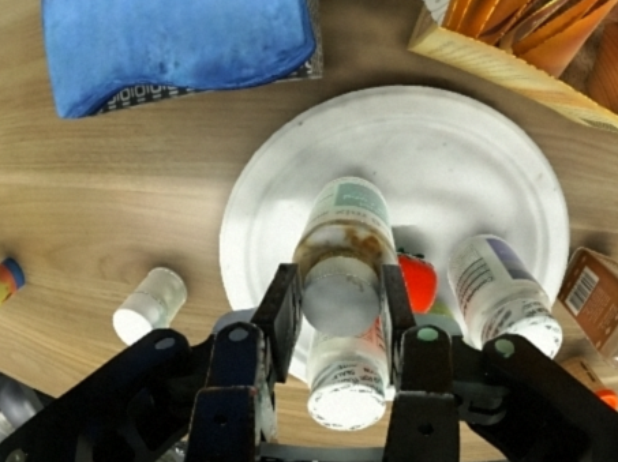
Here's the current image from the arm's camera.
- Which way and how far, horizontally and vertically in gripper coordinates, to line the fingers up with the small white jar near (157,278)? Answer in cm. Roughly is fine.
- Left 13 centimeters; down 5 centimeters
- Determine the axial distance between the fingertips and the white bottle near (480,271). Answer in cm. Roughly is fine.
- ~5 centimeters
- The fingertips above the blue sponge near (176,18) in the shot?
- No
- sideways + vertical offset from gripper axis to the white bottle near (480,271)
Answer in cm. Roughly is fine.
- Right 7 centimeters; down 2 centimeters
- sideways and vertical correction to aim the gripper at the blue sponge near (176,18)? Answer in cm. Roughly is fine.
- Left 6 centimeters; up 10 centimeters
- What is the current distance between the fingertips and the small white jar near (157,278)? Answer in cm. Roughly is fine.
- ~16 centimeters
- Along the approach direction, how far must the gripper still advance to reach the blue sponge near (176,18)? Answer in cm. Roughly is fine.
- ~1 centimeter
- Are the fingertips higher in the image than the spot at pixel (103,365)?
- Yes
